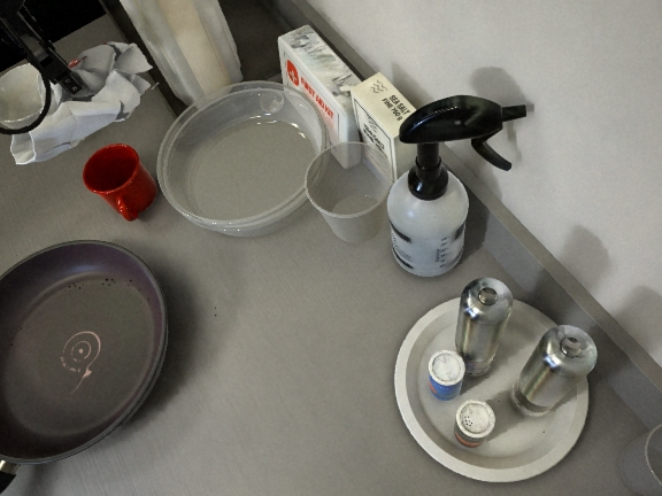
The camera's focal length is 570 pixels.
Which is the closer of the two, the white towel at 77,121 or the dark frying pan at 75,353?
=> The white towel.
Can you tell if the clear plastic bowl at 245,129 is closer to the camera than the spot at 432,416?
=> No.
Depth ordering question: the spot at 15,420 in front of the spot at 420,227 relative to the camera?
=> No.
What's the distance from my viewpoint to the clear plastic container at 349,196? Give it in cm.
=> About 86.6 centimetres.
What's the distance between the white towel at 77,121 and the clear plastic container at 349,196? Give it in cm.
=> About 39.2 centimetres.
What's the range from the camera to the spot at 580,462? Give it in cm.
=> About 66.0 centimetres.
